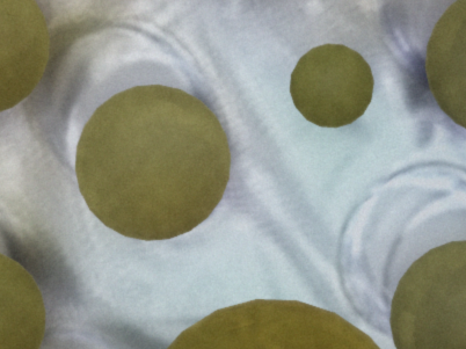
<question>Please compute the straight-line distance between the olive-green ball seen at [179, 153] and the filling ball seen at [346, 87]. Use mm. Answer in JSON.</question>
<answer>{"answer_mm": 40}</answer>
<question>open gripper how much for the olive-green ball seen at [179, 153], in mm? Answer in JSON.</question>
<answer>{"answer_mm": 35}</answer>
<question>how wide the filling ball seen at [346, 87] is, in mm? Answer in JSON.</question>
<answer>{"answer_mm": 19}</answer>
